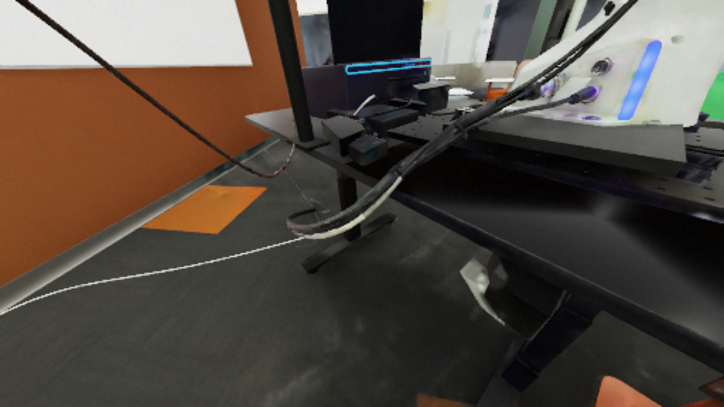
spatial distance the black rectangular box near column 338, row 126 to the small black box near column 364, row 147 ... 111 millimeters.
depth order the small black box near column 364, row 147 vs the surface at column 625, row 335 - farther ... The surface at column 625, row 335.
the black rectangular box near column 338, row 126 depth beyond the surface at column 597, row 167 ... 152 millimeters.
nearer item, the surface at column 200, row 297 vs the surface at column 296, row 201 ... The surface at column 200, row 297.
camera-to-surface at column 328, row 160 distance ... 348 millimeters.
